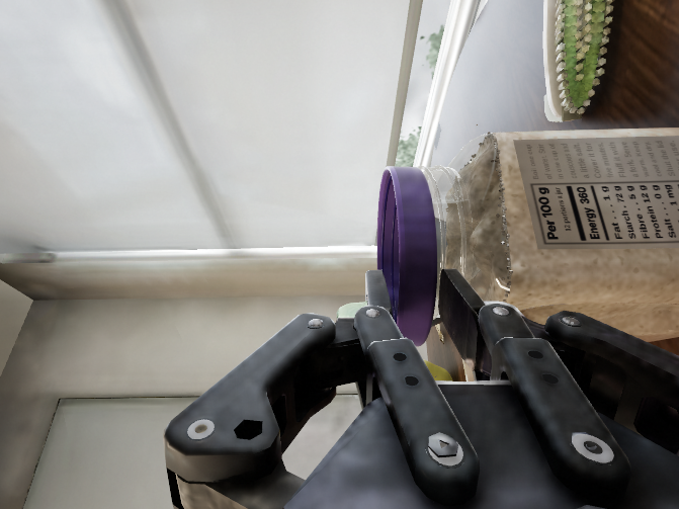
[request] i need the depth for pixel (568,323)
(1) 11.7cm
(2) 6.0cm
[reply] (1) 11.7cm
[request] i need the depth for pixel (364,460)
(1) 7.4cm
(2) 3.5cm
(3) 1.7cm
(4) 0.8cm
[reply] (1) 7.4cm
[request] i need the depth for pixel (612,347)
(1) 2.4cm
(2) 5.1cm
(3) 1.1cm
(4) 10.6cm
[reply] (4) 10.6cm
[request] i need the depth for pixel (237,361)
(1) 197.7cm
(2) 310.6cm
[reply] (1) 197.7cm
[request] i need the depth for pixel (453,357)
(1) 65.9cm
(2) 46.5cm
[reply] (1) 65.9cm
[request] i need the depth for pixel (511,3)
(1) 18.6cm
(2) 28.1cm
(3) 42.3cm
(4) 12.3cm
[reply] (3) 42.3cm
